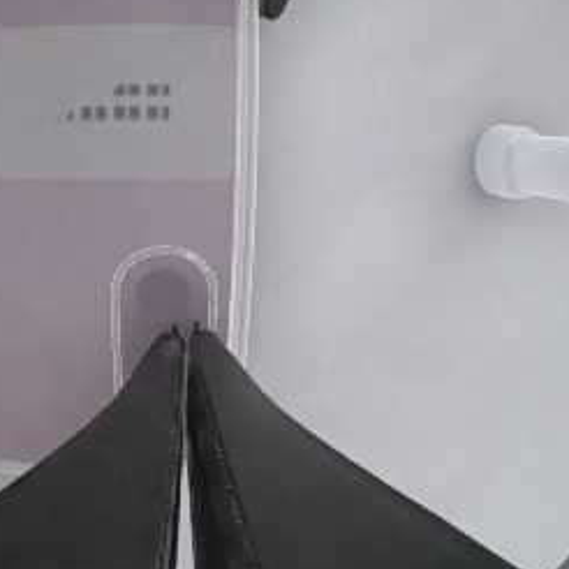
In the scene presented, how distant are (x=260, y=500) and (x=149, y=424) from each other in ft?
0.06

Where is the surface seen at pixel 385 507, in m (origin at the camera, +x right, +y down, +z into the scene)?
(0.009, 0.019, 0.036)

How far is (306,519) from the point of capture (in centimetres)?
3.4

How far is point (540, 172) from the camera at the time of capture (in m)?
0.10

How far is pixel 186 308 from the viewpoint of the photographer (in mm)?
84

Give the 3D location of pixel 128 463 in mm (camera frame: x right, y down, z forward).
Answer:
(-13, 18, 40)

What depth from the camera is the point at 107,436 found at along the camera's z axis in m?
0.04

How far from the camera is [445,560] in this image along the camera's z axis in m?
0.03

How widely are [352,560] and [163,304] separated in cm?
6.3

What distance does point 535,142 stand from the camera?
0.10 m

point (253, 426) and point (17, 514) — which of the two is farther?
point (253, 426)

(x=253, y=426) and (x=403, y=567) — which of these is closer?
(x=403, y=567)

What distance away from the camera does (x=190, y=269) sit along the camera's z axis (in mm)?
83

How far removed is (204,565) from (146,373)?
0.107ft

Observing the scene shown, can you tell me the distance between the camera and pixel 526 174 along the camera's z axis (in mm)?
102
